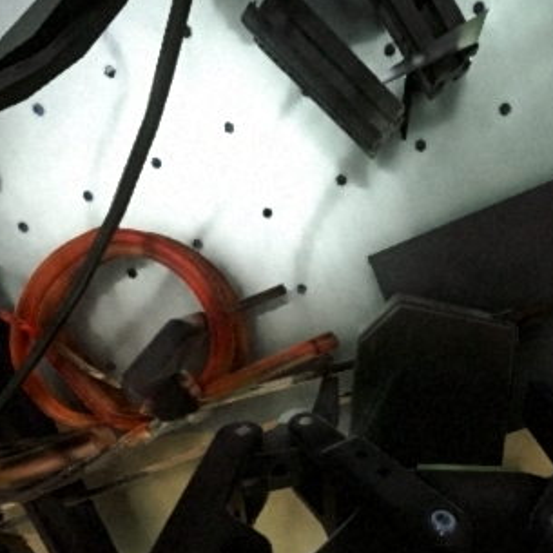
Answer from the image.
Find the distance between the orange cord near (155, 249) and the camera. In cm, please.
Approximately 19.2 cm.
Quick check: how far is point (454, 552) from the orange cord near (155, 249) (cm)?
Approximately 17.5 cm.
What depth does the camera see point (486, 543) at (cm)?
Approximately 5.1 cm.
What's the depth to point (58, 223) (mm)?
Approximately 228 mm.
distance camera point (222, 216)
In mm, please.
Approximately 199 mm.
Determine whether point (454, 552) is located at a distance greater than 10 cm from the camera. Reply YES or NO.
NO.
